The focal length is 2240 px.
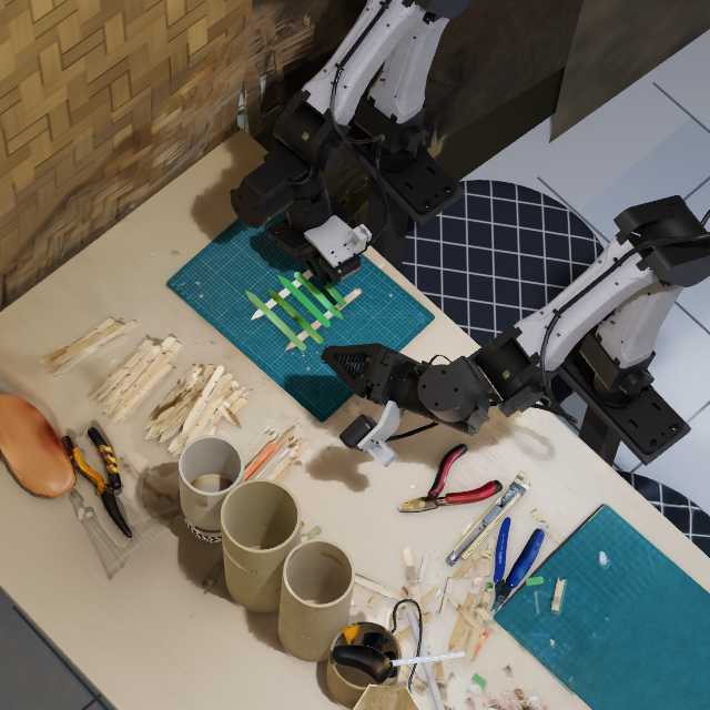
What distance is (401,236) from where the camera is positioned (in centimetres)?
330.5

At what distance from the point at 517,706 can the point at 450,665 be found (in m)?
0.098

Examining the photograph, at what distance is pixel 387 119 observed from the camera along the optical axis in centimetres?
295.8

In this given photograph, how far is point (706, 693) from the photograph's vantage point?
109.78 inches

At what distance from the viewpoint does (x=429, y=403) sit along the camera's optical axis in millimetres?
2584

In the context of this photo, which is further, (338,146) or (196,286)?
(196,286)

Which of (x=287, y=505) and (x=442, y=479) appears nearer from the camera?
(x=287, y=505)

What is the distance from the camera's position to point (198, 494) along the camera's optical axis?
268.7cm

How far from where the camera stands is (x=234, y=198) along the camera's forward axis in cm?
282.1

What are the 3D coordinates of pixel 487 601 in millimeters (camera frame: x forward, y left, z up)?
(2829, -168, -312)

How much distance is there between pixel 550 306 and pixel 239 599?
55.2 cm

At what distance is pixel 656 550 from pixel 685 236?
1.681ft

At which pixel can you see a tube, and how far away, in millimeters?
(269,523), 2782 millimeters

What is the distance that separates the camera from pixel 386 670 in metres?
2.674

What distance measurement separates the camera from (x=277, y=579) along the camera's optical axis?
106.90 inches

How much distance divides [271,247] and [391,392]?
440 mm

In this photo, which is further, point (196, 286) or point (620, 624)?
point (196, 286)

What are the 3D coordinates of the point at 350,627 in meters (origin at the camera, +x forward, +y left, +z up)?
(2.716, 0.006, -0.331)
